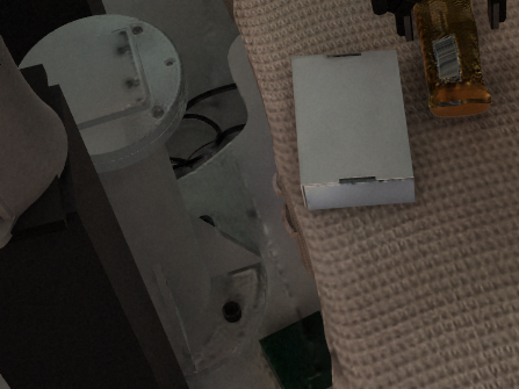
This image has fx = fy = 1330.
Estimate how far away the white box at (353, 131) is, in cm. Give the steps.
Actual size ≈ 13.6 cm
Opposite edges: (347, 53), (359, 206)
Size in pixels = √((359 - 347)² + (206 - 53)²) = 153 px
Depth = focal length × actual size / size in pixels = 1330 × 13.6 / 153 = 118.2 cm
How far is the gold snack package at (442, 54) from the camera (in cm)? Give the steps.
Actual size ≈ 4.8 cm
Opposite edges: (422, 58), (479, 49)
Size in pixels = √((479 - 422)² + (58 - 49)²) = 58 px
Depth = focal length × actual size / size in pixels = 1330 × 4.8 / 58 = 110.1 cm
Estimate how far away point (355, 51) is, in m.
1.193
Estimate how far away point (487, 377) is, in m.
0.998
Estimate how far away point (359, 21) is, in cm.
121.3
